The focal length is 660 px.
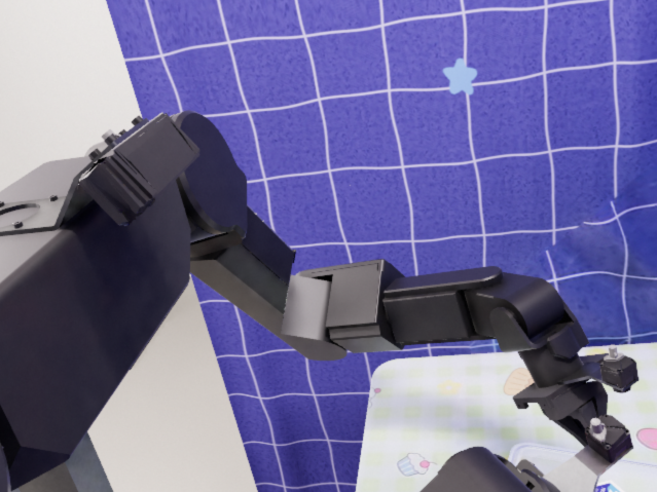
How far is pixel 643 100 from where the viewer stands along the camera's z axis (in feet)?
2.849

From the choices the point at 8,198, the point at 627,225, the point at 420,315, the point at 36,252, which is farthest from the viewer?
the point at 627,225

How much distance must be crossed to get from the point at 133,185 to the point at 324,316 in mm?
546

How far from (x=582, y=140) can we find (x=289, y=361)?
0.632m

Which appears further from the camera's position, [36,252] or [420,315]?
[420,315]

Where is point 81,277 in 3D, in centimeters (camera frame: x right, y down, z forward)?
(-15.5, 2.0, 42.0)

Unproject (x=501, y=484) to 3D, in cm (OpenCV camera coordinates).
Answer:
(12.3, 16.9, 47.5)

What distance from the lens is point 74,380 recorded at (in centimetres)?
40.4

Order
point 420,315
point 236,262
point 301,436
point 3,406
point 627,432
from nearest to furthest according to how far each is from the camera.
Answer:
point 3,406, point 627,432, point 236,262, point 420,315, point 301,436

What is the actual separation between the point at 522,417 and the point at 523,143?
391 mm

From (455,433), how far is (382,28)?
57.8 centimetres

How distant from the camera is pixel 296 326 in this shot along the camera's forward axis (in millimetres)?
881

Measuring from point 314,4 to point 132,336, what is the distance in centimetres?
60.1

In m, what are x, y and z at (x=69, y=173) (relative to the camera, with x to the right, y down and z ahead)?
(-0.205, -0.058, 0.527)

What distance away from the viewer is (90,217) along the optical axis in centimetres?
43.6

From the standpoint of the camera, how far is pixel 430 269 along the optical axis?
106.3 centimetres

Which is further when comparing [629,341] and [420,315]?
[629,341]

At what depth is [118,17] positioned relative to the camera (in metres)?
0.972

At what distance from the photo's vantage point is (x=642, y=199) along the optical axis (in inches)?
37.18

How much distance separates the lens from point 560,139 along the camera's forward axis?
0.917m

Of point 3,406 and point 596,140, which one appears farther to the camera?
point 596,140

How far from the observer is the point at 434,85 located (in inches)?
36.29

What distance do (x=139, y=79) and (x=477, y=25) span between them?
50.8 cm
